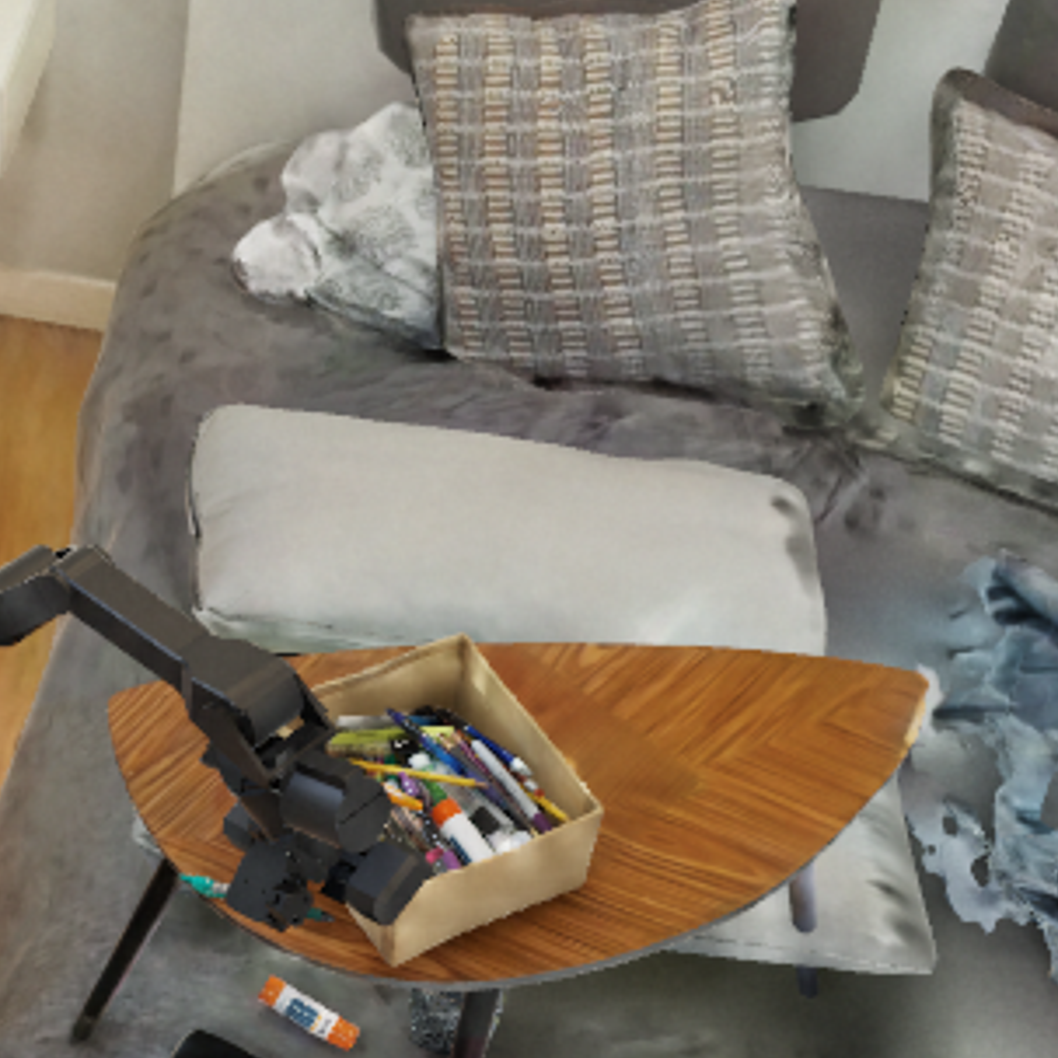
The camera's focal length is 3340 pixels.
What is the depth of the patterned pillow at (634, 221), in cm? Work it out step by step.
Real span ≈ 46.8 cm
Endpoints: (608, 0), (656, 397)
Span in the image = √((656 − 608)² + (397 − 0)²) = 400 px
Distance = focal length × real span ÷ span in the image = 3340 × 46.8 ÷ 400 = 390.8 cm
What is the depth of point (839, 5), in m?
4.041
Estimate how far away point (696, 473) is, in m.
3.705
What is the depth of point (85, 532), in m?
3.981
